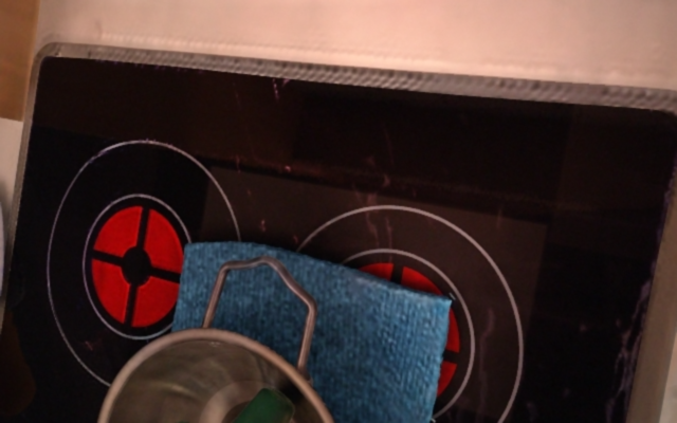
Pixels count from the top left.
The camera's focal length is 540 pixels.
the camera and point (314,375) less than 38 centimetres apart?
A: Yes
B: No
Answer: A
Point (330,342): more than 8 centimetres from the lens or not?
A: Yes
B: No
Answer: A
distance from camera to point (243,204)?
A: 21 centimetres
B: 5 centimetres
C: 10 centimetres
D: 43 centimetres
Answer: A
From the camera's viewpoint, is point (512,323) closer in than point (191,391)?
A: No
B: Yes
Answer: B
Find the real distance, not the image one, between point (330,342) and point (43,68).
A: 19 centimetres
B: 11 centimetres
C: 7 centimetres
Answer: A
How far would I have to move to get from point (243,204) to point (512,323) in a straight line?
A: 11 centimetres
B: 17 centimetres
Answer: A
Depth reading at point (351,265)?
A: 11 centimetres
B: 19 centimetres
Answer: B
